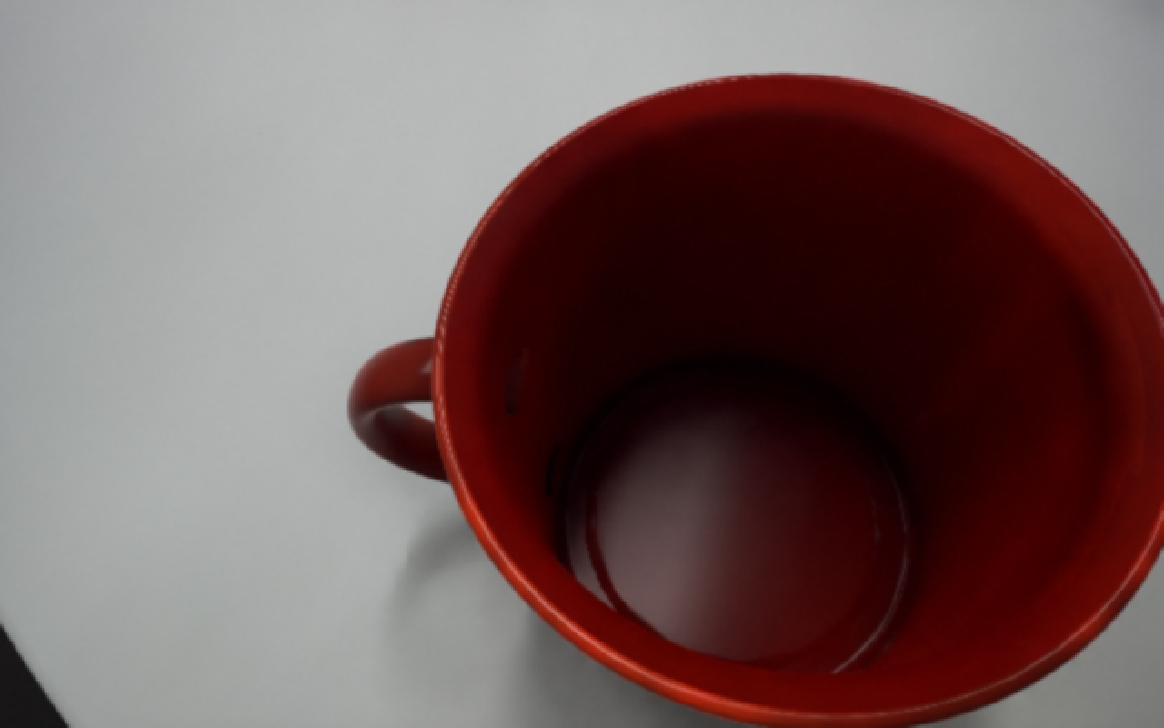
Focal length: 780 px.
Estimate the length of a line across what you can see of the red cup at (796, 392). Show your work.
True size ≈ 8.9 cm
Endpoints: (520, 171), (1098, 635)
Apparent size = √((1098 - 520)² + (635 - 171)²) = 741 px
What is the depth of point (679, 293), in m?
0.159
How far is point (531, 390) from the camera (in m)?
0.137
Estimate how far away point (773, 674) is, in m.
0.082
